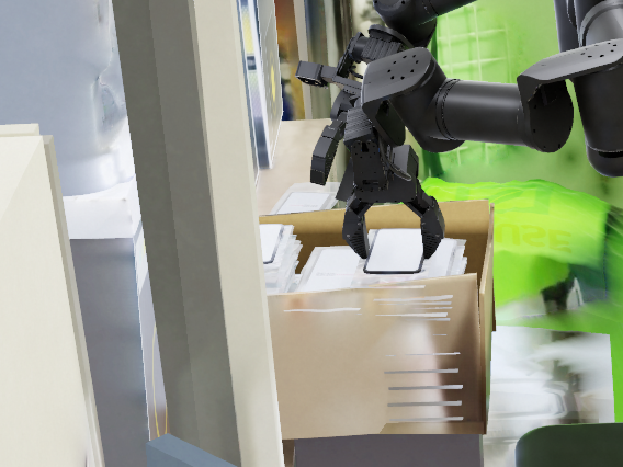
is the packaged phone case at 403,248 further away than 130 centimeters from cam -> Yes.
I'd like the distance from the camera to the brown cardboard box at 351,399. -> 313 centimeters.
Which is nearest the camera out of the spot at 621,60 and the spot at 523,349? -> The spot at 621,60.
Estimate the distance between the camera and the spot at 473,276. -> 304 centimeters.
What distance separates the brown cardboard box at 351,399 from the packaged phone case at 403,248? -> 22 centimeters.
